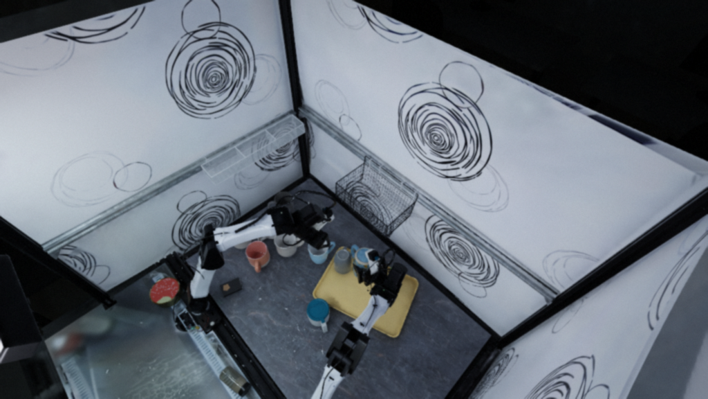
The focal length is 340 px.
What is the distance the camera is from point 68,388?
116.5 centimetres

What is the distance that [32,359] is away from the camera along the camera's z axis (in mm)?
1219

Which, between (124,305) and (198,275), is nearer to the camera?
(198,275)

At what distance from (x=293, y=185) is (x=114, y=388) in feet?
3.572

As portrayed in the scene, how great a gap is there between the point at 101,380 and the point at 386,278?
1058mm

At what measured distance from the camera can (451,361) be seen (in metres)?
1.264

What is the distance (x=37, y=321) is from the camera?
1.442m

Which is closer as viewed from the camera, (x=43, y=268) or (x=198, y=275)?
(x=198, y=275)

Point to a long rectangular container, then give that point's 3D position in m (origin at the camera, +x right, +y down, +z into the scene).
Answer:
(233, 158), at (-0.490, -0.167, 1.380)

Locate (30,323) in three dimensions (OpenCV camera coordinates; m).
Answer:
(-0.411, 0.157, 0.431)

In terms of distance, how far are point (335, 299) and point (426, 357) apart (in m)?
0.408

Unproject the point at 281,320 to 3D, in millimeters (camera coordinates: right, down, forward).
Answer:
(-287, 474, 1335)

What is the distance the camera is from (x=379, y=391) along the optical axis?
1.196 meters

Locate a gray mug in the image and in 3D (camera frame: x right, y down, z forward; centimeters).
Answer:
[344, 256], at (-3.8, 23.5, 139.9)

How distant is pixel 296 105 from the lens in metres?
1.467

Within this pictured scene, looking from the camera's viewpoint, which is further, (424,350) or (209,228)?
(424,350)

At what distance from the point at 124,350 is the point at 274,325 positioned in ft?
1.779

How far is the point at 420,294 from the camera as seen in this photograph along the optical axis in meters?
1.420

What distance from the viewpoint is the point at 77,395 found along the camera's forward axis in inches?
45.44
